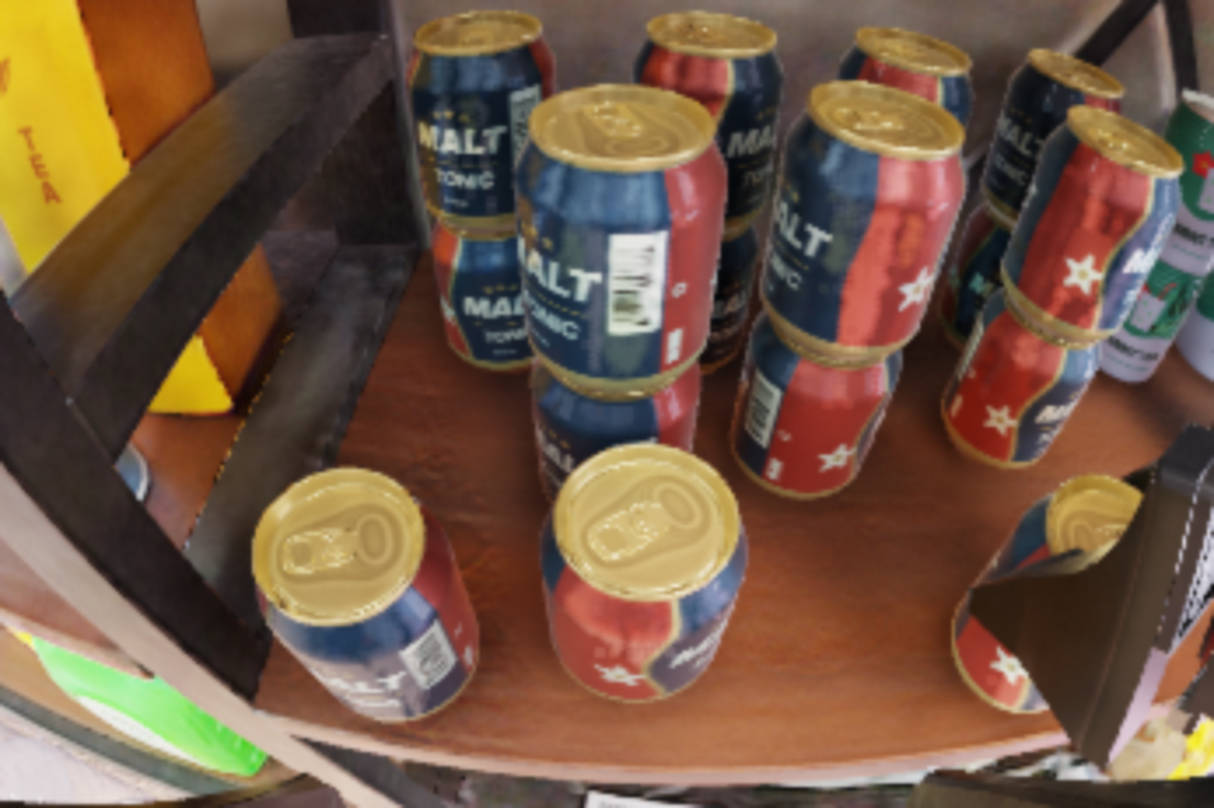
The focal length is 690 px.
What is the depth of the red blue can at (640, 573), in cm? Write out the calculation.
Physical size ~ 5.9 cm
Endpoints: (543, 573), (745, 573)
Size in the image = 745 - 543 = 202 px
Depth = focal length * physical size / size in the image = 690 * 5.9 / 202 = 20.2 cm
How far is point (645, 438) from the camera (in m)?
0.238
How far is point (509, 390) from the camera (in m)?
0.356
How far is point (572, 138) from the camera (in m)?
0.191
